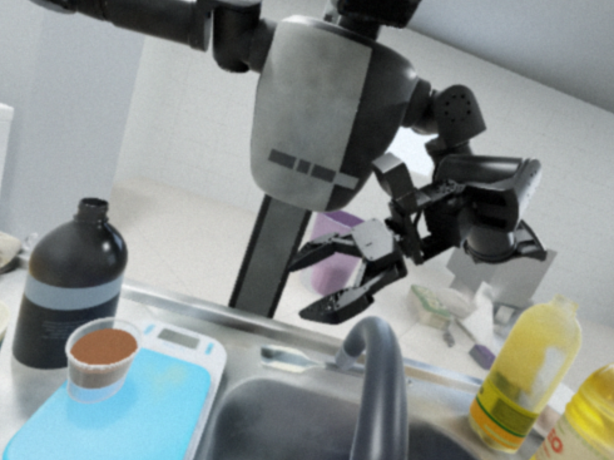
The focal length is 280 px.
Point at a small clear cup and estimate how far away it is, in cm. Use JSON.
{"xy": [102, 355], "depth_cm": 27.9}
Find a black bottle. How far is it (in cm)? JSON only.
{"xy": [67, 291], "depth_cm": 29.5}
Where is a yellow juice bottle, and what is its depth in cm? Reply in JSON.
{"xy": [550, 357], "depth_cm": 38.8}
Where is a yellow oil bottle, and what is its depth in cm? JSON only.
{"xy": [607, 425], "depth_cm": 31.0}
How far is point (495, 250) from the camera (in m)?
0.509
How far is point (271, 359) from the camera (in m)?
0.443
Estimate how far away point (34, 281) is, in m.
0.291
